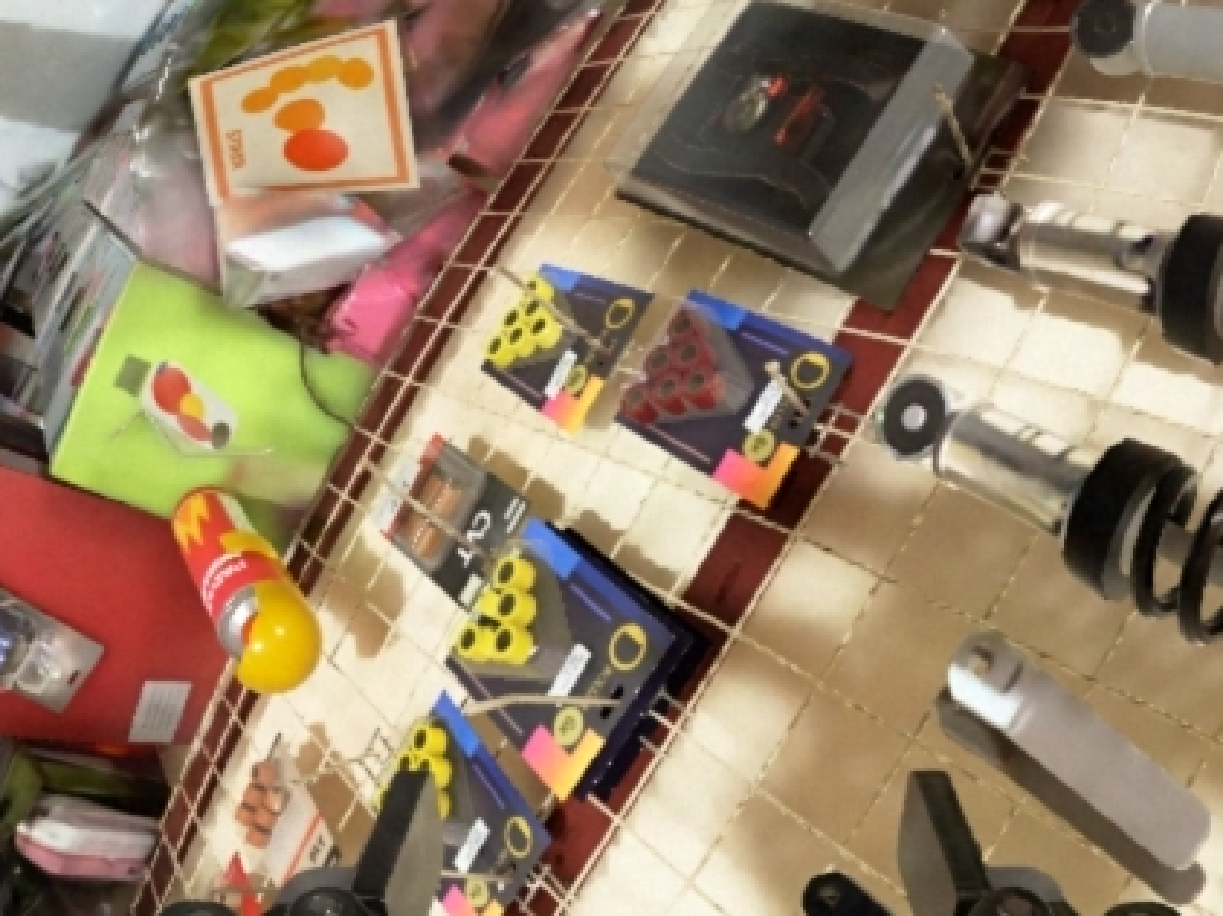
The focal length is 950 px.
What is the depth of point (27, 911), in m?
0.627
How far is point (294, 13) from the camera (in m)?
0.544
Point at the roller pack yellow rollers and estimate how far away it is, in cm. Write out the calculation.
Position in the image: (554, 644)
Edge pixels: (493, 720), (611, 581)
Size in the image = √((611 − 493)² + (720 − 581)²) = 182 px
Physical size ≈ 8.8 cm
Distance = focal length × physical size ÷ size in the image = 950 × 8.8 ÷ 182 = 45.9 cm
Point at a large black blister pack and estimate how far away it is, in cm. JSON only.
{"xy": [775, 146], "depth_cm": 46.7}
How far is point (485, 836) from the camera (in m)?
0.435
